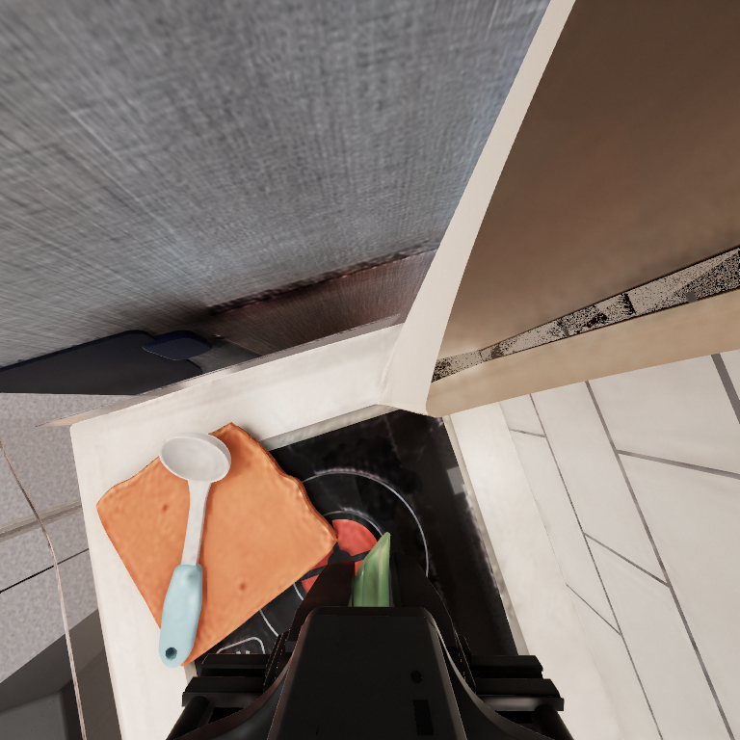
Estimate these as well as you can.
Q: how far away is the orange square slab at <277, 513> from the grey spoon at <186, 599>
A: 6.2 cm
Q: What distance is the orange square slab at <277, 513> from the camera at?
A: 15.2 cm
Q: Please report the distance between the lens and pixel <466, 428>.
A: 16.9 cm
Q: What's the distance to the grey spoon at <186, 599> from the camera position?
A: 14.0 cm
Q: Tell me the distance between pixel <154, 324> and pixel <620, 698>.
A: 41.0 cm
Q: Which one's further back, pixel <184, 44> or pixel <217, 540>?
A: Pixel <217, 540>
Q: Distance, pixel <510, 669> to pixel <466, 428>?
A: 10.9 cm
